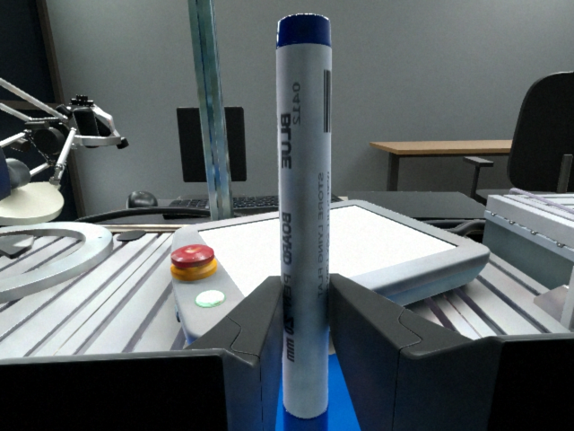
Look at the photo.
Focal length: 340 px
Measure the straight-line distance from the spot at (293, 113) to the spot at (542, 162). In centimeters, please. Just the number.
200.7
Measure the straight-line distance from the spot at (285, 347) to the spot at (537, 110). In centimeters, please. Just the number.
192.8
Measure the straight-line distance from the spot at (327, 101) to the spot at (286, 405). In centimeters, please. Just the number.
9.3
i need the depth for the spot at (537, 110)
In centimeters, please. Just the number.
155.2
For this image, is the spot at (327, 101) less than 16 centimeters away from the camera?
yes
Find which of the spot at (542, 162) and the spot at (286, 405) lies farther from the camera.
spot at (542, 162)
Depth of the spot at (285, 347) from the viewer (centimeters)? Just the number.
10.3
